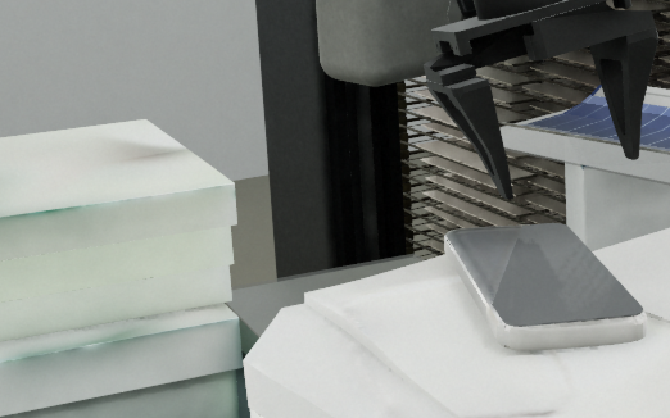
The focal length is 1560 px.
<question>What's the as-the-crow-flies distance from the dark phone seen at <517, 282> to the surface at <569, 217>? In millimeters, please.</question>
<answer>The vector from the dark phone seen at <517, 282> to the surface at <569, 217> has a length of 501 mm.</answer>
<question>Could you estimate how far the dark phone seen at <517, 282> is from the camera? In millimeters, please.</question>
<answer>Along the camera's viewing axis, the dark phone seen at <517, 282> is 808 mm out.</answer>
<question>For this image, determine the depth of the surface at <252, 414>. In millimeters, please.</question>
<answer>The z-distance from the camera to the surface at <252, 414> is 846 mm.</answer>
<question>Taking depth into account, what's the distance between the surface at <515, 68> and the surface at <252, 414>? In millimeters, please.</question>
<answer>The surface at <515, 68> and the surface at <252, 414> sit about 1300 mm from each other.</answer>
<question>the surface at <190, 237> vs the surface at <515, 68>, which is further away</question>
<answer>Between the surface at <190, 237> and the surface at <515, 68>, the greater distance from the camera belongs to the surface at <515, 68>.</answer>
